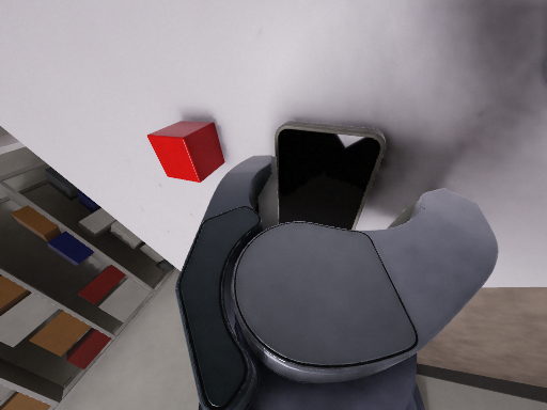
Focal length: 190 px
If the hand keeps moving straight where it points, how far until the fingertips are level with the red cube? Use a full sentence. Answer: The along-axis distance from the fingertips to the red cube works out to 1.4cm.
What's the straight-line gap from fingertip to the spot at pixel x=343, y=12? Use a full sentence. Answer: The distance from the fingertips to the spot at pixel x=343, y=12 is 10.6cm.
How far ahead of the fingertips, along the approach axis, is the spot at pixel x=216, y=30? Use a full sentence. Answer: The spot at pixel x=216, y=30 lies ahead of the gripper tips, along the gripper axis, by 4.2cm.
Can you confirm the red cube lies to the right of the end effector? (yes/no) Answer: No
